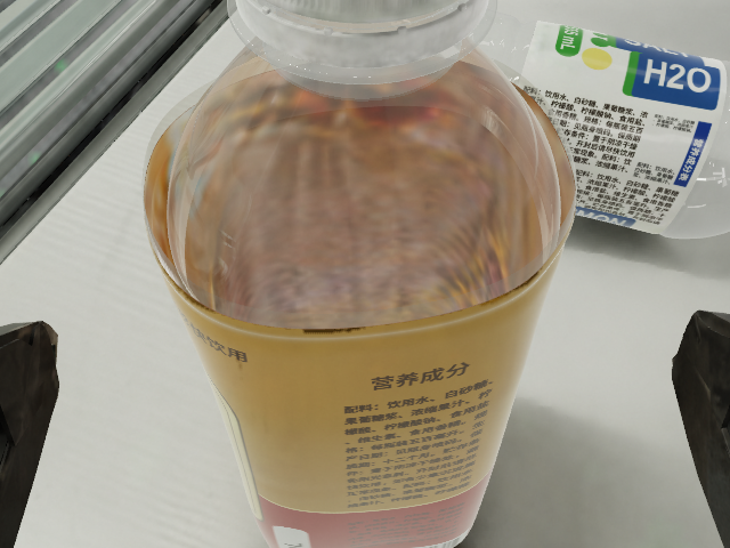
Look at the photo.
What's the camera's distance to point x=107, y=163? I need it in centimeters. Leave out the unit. 29.7
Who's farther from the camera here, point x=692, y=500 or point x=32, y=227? point x=32, y=227
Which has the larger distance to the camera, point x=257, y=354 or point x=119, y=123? point x=119, y=123
